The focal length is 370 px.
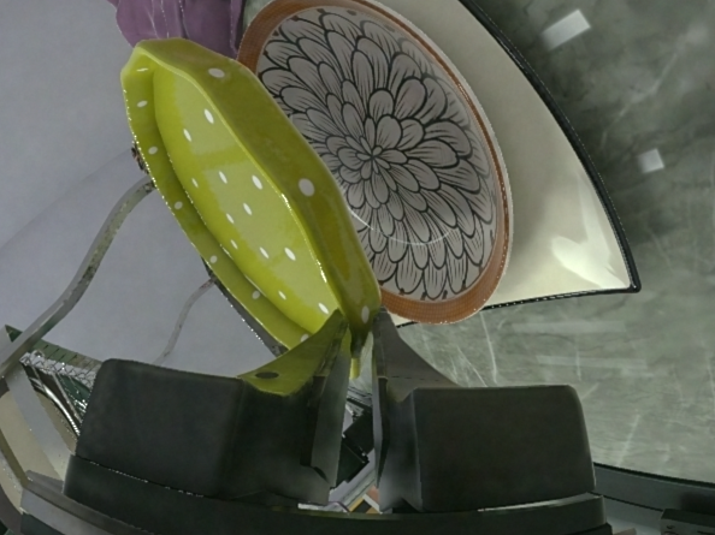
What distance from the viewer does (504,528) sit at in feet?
0.08

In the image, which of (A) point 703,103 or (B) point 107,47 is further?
(B) point 107,47

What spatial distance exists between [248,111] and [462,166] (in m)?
0.11

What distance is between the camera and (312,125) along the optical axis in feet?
0.77

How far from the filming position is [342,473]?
541 millimetres

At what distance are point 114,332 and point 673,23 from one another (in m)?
0.95

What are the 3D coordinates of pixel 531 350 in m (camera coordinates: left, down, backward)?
(-0.122, 0.059, -0.235)

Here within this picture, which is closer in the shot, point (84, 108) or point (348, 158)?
point (348, 158)

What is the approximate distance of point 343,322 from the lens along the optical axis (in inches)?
4.69

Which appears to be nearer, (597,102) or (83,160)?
(597,102)

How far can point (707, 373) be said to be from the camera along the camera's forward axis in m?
0.13

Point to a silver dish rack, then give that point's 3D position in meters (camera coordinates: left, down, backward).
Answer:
(29,405), at (0.326, 0.135, -0.243)

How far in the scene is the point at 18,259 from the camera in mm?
611

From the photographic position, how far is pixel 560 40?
0.11 m

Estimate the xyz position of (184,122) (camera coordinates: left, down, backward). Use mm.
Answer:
(89, -74, -164)

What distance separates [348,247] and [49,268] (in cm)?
89.4

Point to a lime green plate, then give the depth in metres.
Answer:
(208, 138), 0.154 metres

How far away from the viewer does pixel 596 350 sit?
18.6cm

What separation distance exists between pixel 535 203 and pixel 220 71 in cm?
13.5
